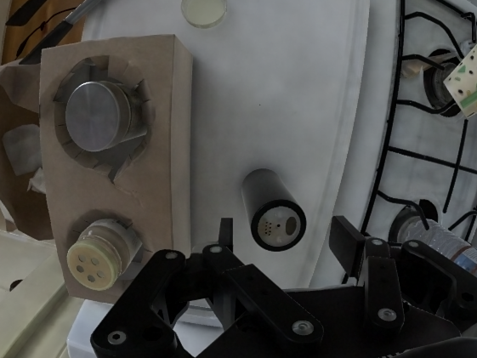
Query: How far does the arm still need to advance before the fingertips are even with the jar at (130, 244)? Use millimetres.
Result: roughly 26mm
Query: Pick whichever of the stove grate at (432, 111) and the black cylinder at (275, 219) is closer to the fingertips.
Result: the black cylinder
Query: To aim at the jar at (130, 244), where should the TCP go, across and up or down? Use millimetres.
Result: 108mm to the left and 27mm down
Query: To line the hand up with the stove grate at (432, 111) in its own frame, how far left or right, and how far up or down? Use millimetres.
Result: 206mm to the right and 84mm up
